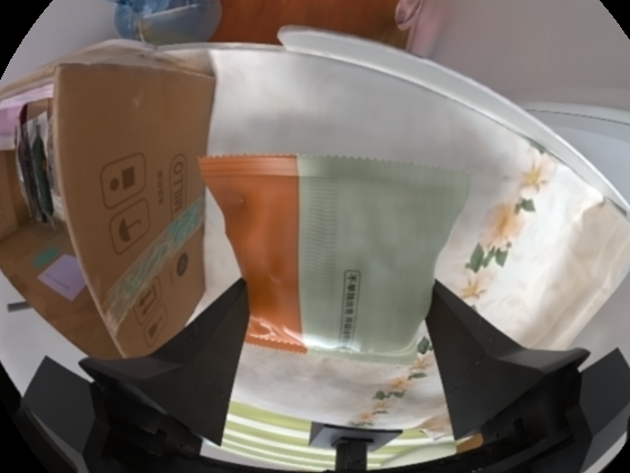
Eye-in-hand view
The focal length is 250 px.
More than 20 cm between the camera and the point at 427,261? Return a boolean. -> false
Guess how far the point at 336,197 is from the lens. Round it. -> 9 cm
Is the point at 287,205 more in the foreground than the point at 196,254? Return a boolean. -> true
